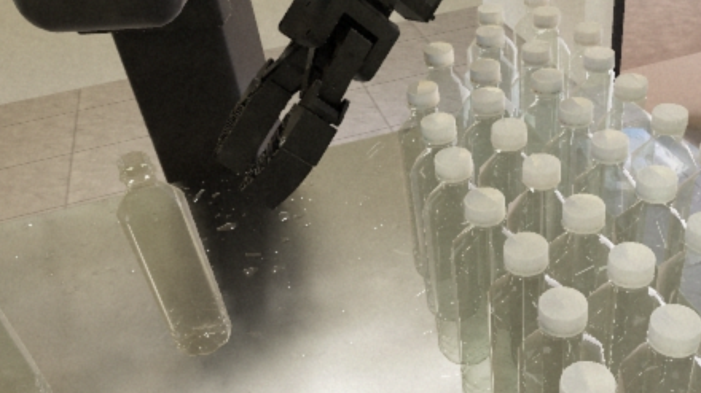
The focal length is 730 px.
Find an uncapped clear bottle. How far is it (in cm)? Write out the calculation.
Position in the image: (177, 250)
Edge pixels: (138, 266), (200, 239)
Span in pixels = √((200 − 138)² + (266 − 239)²) = 68 px
Real span ≈ 5.8 cm
Depth = focal length × real span ÷ span in pixels = 730 × 5.8 ÷ 68 = 62.3 cm
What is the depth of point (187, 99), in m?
1.00
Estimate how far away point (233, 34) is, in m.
0.98
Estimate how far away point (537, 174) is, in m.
0.55
